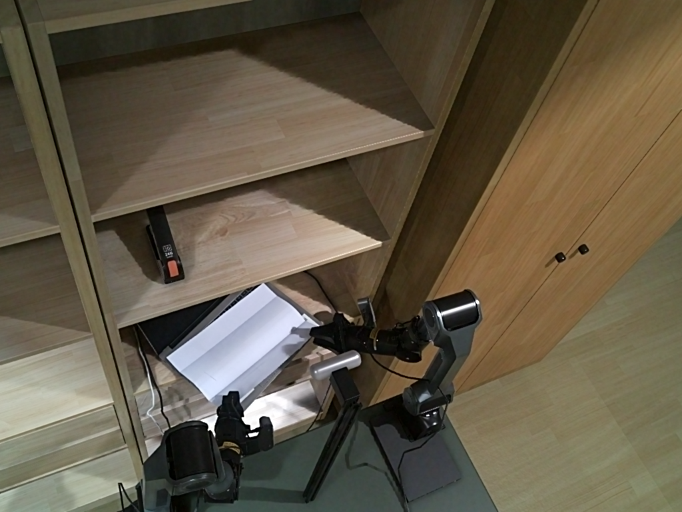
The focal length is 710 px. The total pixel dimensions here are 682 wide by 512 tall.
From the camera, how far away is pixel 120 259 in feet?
4.447

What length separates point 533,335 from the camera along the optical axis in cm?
226.3

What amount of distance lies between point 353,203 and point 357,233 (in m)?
0.076

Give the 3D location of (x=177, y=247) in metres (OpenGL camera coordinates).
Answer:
(-0.319, 0.018, -1.389)

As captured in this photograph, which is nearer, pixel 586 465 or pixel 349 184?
pixel 349 184

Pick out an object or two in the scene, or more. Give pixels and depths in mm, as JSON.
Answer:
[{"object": "white paper", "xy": [270, 333], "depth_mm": 1658}, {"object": "black stapler", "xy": [169, 262], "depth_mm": 1312}]

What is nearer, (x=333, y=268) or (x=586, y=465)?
(x=333, y=268)

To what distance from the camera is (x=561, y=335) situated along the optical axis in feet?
7.994

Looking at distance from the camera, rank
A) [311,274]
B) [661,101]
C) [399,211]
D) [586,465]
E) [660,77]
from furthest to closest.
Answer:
1. [586,465]
2. [311,274]
3. [399,211]
4. [661,101]
5. [660,77]

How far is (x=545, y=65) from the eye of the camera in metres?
1.003

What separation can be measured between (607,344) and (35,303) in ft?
7.136

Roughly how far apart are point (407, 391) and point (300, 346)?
0.272 meters

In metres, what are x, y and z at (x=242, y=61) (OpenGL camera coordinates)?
(-0.166, 0.329, -1.204)

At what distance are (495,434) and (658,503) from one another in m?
0.596

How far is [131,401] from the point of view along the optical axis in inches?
62.85

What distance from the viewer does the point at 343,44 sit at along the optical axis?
4.151 feet

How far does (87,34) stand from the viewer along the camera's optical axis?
1.221 meters

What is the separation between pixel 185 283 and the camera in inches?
53.14
